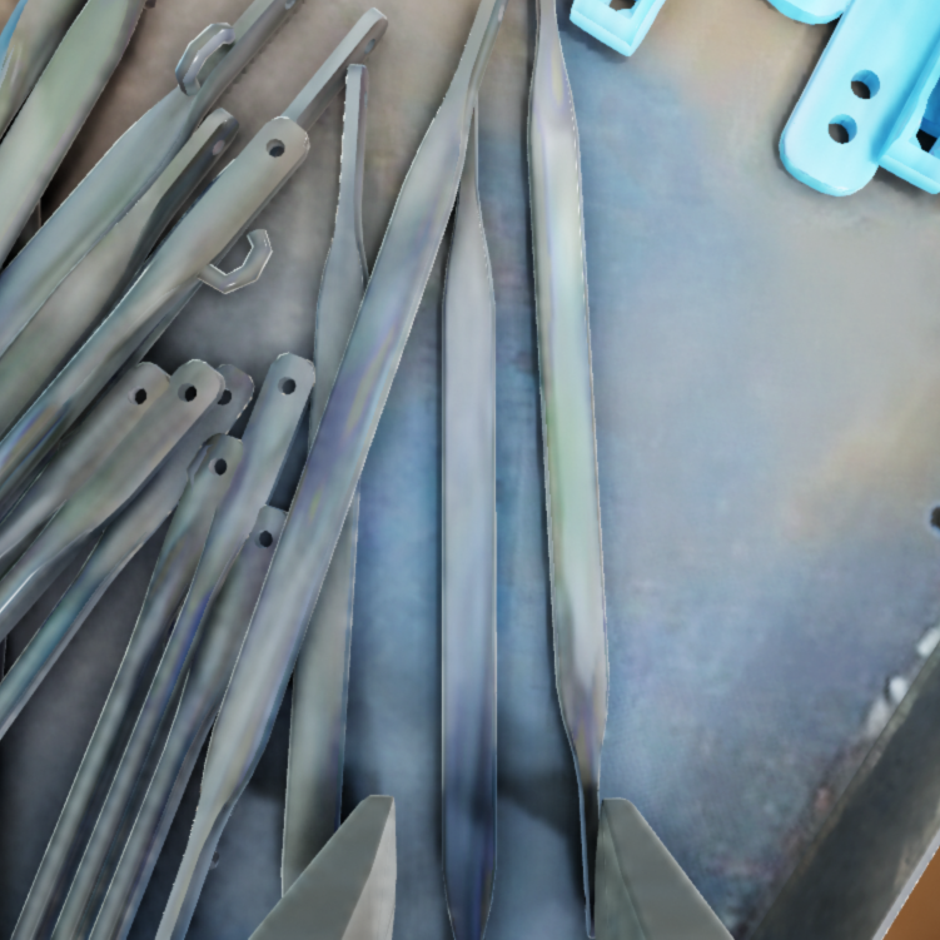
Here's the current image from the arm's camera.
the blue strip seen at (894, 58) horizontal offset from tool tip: 0.048 meters to the right.
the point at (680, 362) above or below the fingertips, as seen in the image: Above.
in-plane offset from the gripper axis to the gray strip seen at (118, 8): 0.041 meters to the left and 0.084 meters up.
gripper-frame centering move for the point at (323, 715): 0.019 meters to the left and 0.012 meters up.
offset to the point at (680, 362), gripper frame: 0.023 meters to the right, 0.046 meters up and 0.029 meters forward.
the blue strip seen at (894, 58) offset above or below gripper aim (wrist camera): 0.079 meters up.
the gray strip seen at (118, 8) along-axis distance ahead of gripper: 0.039 meters.
